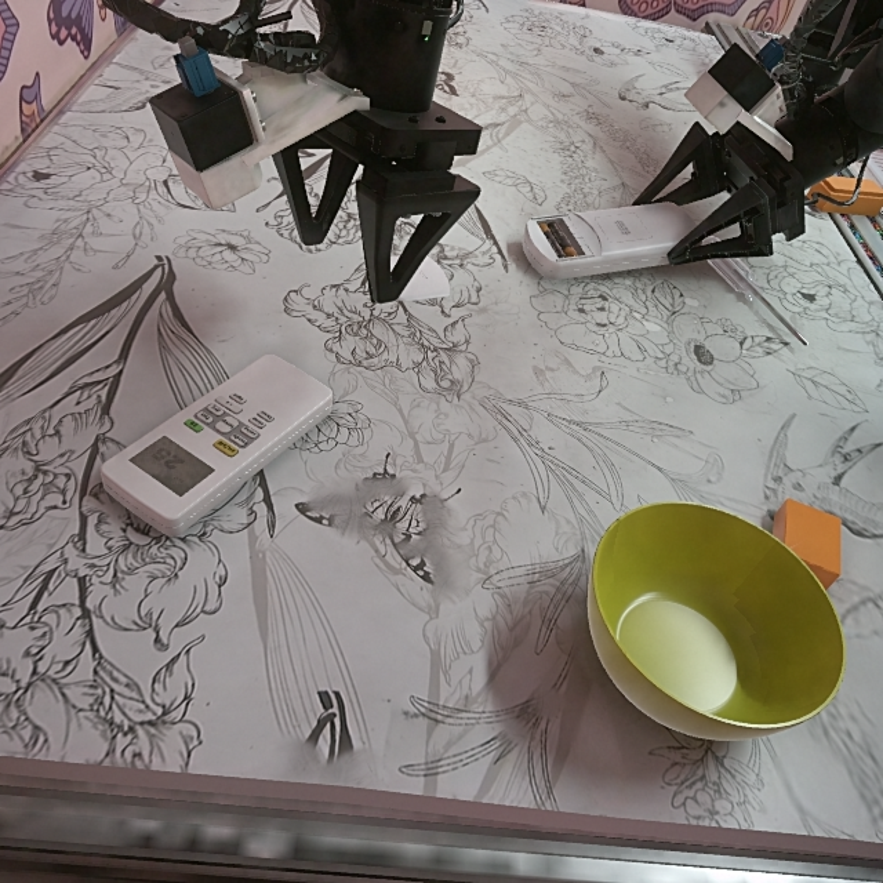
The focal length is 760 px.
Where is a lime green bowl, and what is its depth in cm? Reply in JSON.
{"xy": [702, 598], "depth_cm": 38.6}
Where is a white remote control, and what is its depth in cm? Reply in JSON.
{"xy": [222, 449], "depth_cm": 38.9}
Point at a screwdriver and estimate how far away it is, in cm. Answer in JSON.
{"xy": [747, 280], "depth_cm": 60.5}
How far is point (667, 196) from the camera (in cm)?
63.8
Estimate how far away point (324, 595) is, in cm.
36.0
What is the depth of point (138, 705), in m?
0.311
